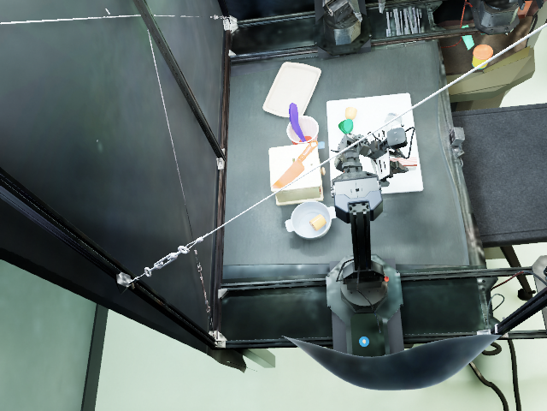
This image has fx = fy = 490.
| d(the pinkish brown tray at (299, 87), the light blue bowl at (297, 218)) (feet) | 1.6 |
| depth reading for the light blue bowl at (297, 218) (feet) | 4.9 |
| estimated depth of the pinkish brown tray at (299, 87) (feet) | 5.6 |
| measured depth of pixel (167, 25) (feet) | 4.0 |
